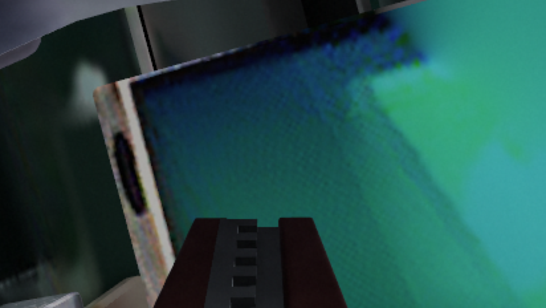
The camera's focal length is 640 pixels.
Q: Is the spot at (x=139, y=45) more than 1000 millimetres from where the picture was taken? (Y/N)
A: N
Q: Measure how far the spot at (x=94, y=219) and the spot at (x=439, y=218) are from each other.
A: around 306 millimetres
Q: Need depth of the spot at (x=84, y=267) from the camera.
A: around 494 millimetres
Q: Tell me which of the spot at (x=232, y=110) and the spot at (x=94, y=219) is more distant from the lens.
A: the spot at (x=94, y=219)
